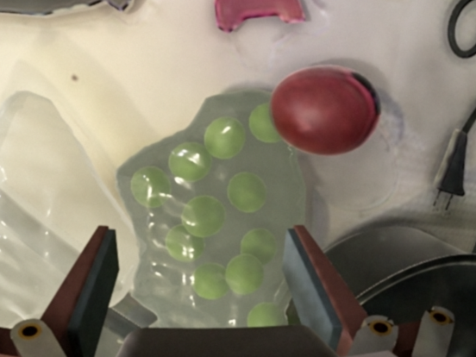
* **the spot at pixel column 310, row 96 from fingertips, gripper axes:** 5.9cm right, 5.2cm up, 5.8cm forward
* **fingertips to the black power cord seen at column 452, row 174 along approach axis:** 9.6cm
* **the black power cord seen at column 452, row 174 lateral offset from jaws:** 19.6cm right
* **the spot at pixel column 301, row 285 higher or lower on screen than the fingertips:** lower
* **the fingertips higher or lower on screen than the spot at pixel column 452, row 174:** lower
